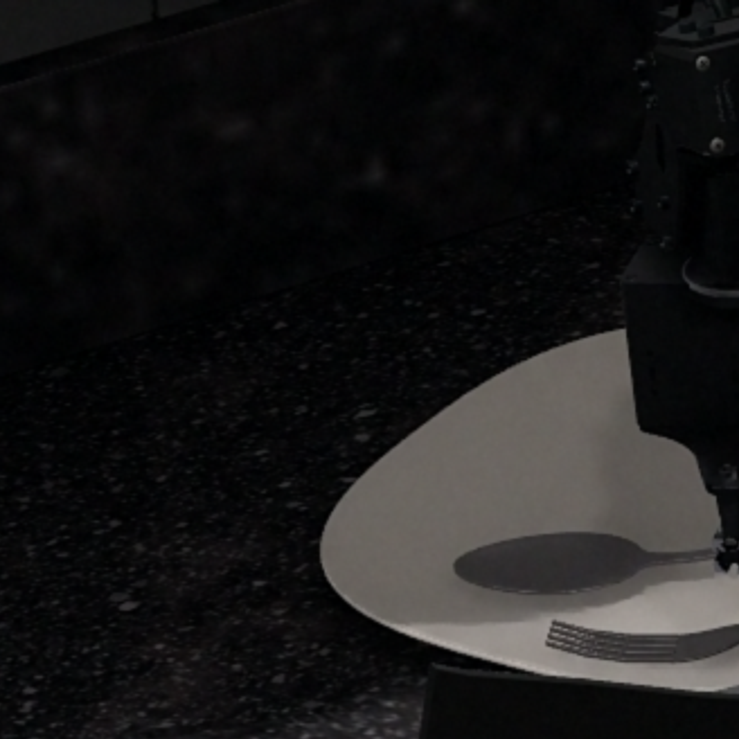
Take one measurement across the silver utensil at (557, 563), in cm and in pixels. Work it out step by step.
Actual span ≈ 6.7 cm
Edges: (452, 563), (671, 563)
Span in pixels = 671 − 452 = 219 px
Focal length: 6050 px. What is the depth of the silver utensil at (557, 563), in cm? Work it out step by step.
Depth = focal length × actual span / span in pixels = 6050 × 6.7 / 219 = 185.1 cm
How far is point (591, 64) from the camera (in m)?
2.050
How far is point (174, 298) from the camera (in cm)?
200.9
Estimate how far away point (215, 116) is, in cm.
198.9
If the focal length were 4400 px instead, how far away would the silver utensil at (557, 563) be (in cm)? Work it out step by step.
Depth = focal length × actual span / span in pixels = 4400 × 6.7 / 219 = 134.6 cm
